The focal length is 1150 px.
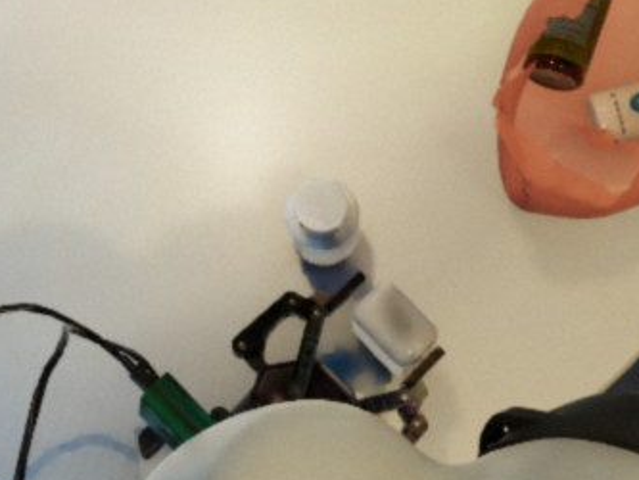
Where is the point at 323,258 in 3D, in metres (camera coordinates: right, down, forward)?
(0.002, 0.014, 0.884)

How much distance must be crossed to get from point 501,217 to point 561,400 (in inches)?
5.79

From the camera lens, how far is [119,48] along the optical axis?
960 mm

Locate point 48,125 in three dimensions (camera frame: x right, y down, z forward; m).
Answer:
(-0.228, -0.096, 0.948)

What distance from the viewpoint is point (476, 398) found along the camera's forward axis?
2.937ft

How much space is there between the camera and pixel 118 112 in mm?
949

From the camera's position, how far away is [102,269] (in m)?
0.923

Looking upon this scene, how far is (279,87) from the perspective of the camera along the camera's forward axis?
3.112ft

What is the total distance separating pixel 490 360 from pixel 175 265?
0.258 metres

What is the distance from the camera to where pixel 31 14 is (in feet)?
3.178

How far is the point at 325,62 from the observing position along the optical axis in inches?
37.46

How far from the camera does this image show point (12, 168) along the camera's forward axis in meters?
0.942

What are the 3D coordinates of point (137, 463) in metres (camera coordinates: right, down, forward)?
(-0.143, 0.174, 0.893)

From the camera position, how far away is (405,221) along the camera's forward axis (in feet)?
3.029
